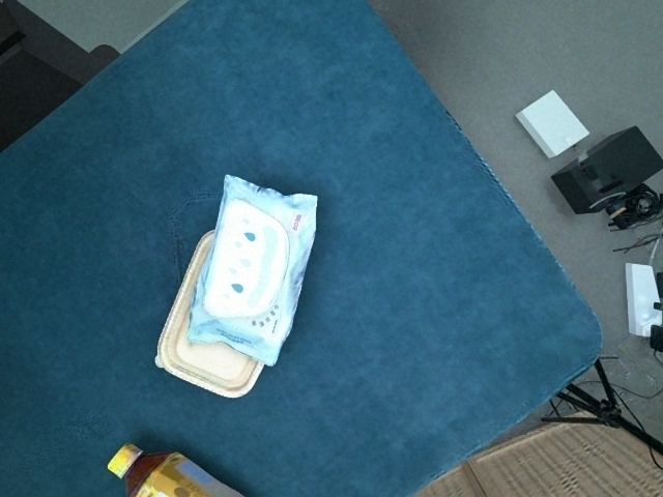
[INFO] the black stand at (606, 410) to the light blue wet wipes pack at (248, 231) dist (cm): 93.2
[INFO] the light blue wet wipes pack at (248, 231) depth estimate (cm): 33.8
[INFO] range to the black stand at (606, 410) (cm): 74.6
[INFO] farther from lens, the surface at (227, 355) or the surface at (49, 29): surface at (49, 29)
[INFO] the surface at (24, 25) → the surface at (66, 97) length (cm): 10.0
[INFO] farther from viewpoint the surface at (195, 314) vs the surface at (24, 25): surface at (24, 25)
[INFO] farther from lens, the surface at (223, 275) or the surface at (66, 97): surface at (66, 97)
[INFO] the surface at (167, 333) camera range (cm): 37.8
